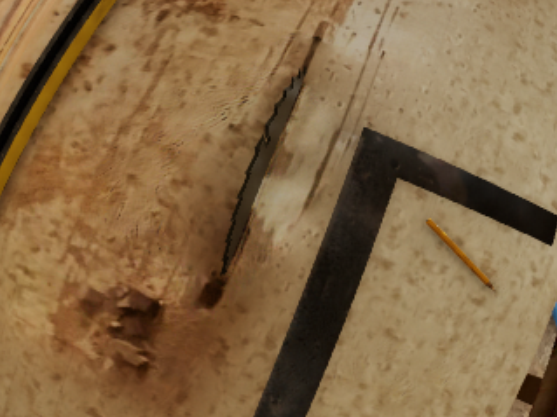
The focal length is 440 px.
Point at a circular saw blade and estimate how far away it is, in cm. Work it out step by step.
Location: (247, 198)
Edges: (223, 252), (293, 77)
Size in pixels = sqrt((293 - 223)**2 + (252 - 77)**2) = 188 px
True size ~ 18.5 cm
Distance = focal length * true size / size in pixels = 440 * 18.5 / 188 = 43.3 cm
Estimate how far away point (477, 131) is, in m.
0.469
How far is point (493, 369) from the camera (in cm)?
44.8
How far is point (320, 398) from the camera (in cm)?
43.6
